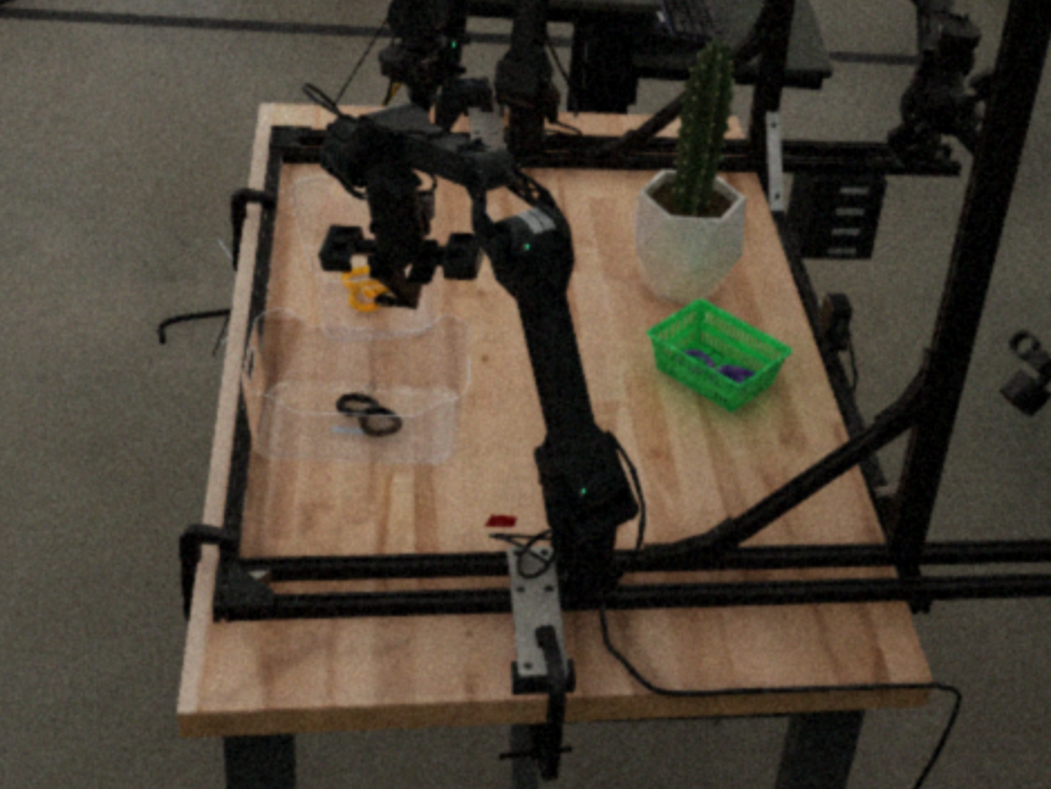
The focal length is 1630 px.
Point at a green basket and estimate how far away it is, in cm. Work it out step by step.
Pixel: (664, 350)
Edges: (661, 321), (769, 385)
Apparent size = sqrt((769 - 661)**2 + (385 - 321)**2) = 126 px
Actual size ~ 16.1 cm
Depth = focal length * actual size / apparent size = 1630 * 16.1 / 126 = 208.3 cm
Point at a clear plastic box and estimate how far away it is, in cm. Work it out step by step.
Pixel: (422, 388)
Edges: (242, 382), (468, 392)
Apparent size = sqrt((468 - 242)**2 + (392 - 382)**2) = 226 px
Actual size ~ 27.2 cm
Depth = focal length * actual size / apparent size = 1630 * 27.2 / 226 = 196.2 cm
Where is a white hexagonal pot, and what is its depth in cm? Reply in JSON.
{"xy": [691, 267], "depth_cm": 217.2}
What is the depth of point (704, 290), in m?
2.228
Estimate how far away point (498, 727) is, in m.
2.684
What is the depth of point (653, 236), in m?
2.175
